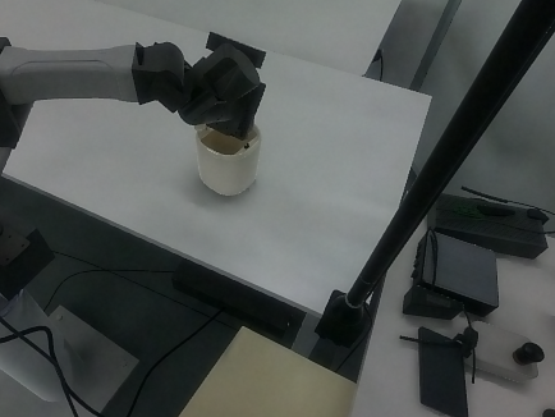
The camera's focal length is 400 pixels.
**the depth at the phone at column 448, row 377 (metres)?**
0.763

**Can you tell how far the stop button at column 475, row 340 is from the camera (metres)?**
0.778

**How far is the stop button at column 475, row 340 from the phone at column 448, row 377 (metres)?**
0.084

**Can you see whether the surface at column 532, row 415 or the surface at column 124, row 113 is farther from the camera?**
surface at column 124, row 113

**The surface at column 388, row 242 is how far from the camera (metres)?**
0.578

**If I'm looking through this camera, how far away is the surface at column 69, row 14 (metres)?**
1.354

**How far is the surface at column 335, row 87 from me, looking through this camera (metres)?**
1.240

